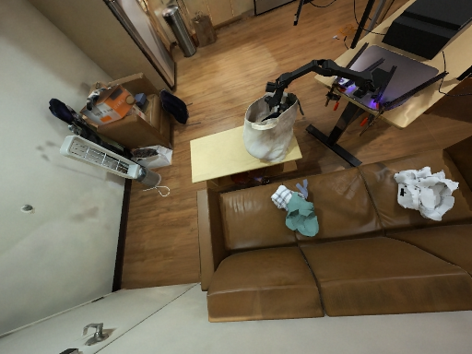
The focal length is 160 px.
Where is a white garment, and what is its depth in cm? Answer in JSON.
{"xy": [433, 202], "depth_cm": 99.7}
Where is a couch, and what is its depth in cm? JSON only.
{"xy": [277, 266], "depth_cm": 91.3}
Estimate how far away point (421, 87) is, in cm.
95.6
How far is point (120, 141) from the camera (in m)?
1.995
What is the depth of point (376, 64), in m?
1.077
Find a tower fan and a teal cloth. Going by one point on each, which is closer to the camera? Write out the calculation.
Tower fan: pixel (136, 170), depth ≈ 186.3 cm
Teal cloth: pixel (303, 212), depth ≈ 109.6 cm
Comparison: 109.6 < 186.3
Closer: teal cloth
